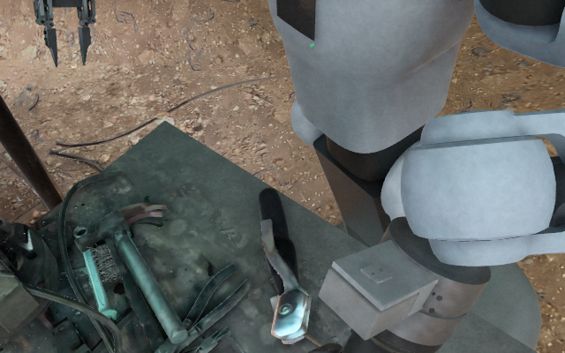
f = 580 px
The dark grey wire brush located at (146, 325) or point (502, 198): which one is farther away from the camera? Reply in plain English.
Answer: Of the dark grey wire brush located at (146, 325) and point (502, 198), the one with the larger depth is the dark grey wire brush located at (146, 325).
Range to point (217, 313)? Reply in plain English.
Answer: The distance between the lens and point (217, 313) is 76.8 centimeters.
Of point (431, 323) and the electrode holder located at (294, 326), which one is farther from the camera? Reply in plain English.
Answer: In this photo, of the electrode holder located at (294, 326) and point (431, 323), the more distant one is the electrode holder located at (294, 326).
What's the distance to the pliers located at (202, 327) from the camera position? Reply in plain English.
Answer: The pliers located at (202, 327) appears at a camera distance of 75.8 centimeters.
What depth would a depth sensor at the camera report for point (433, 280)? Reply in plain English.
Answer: The depth of point (433, 280) is 35.8 centimeters.
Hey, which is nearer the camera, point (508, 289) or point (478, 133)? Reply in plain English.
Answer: Looking at point (508, 289) and point (478, 133), what sits nearer the lens is point (478, 133).
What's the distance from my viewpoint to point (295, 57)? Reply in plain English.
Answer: The camera sees point (295, 57) at a depth of 73.4 centimeters.
